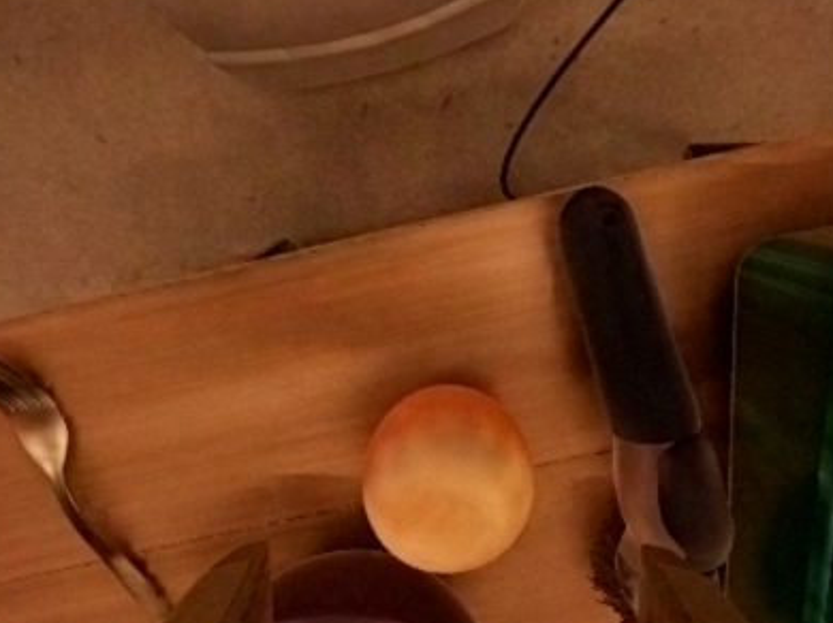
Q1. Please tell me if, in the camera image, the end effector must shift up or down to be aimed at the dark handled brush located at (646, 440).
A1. up

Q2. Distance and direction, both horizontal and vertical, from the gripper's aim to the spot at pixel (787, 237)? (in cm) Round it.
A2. right 14 cm, up 10 cm

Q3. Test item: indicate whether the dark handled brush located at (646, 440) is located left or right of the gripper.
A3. right

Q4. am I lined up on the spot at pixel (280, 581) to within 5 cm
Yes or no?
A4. no

